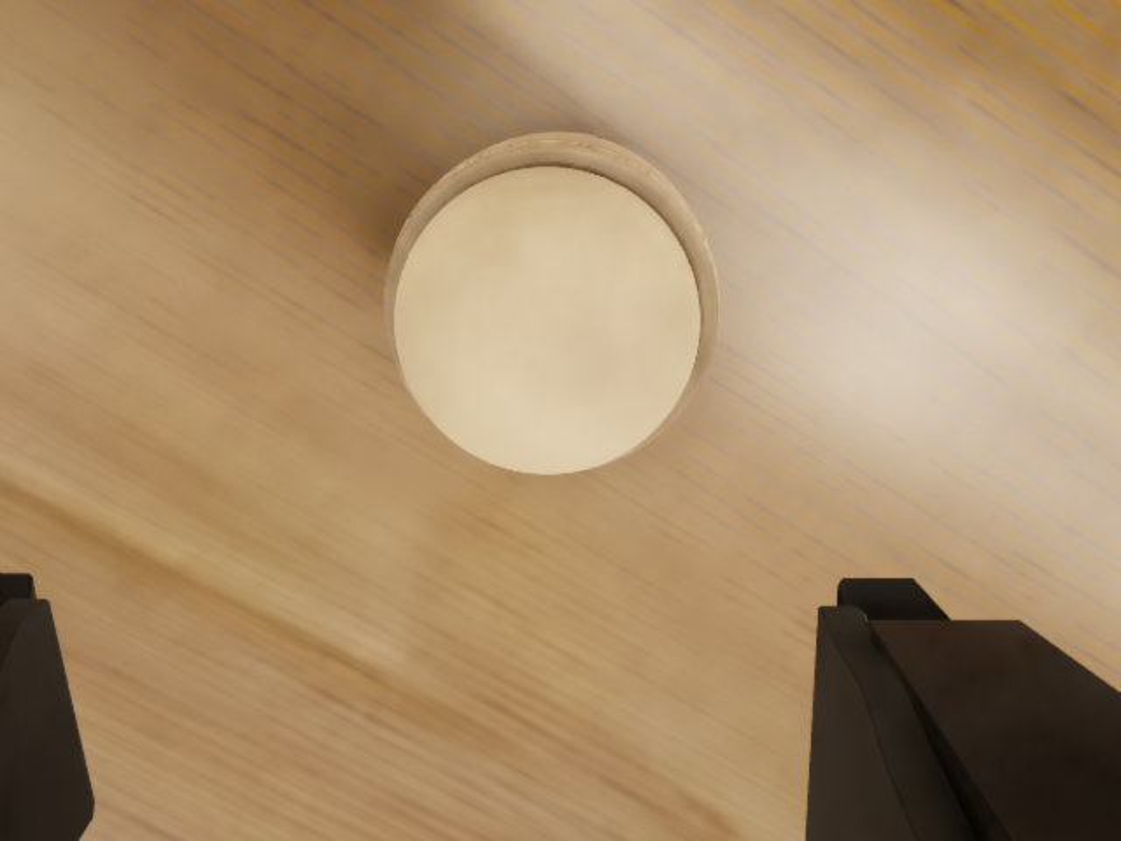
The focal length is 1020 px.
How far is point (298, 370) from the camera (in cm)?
20.4
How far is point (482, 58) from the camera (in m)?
0.182
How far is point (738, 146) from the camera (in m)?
0.185
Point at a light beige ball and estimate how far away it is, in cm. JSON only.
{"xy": [592, 286], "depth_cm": 11.9}
